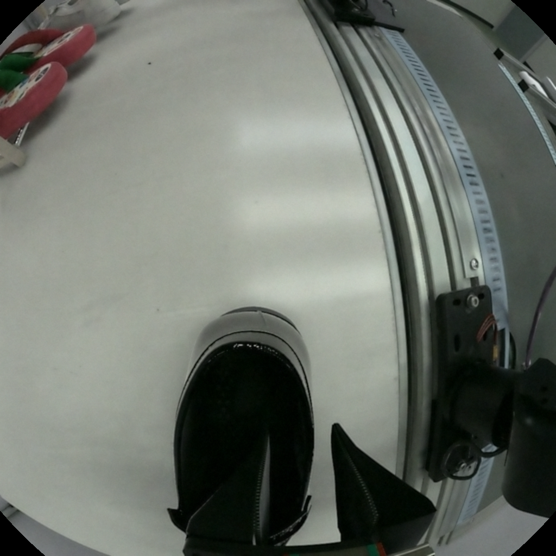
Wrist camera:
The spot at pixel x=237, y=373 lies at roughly 151 mm from the camera.
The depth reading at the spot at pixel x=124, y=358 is 176 mm.
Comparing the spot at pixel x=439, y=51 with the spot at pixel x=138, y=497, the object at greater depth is the spot at pixel x=439, y=51.
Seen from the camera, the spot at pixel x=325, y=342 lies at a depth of 187 mm.
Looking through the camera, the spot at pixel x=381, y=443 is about 179 mm away.
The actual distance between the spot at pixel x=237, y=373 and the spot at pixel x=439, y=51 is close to 562 mm.
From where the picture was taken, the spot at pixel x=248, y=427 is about 153 mm away.
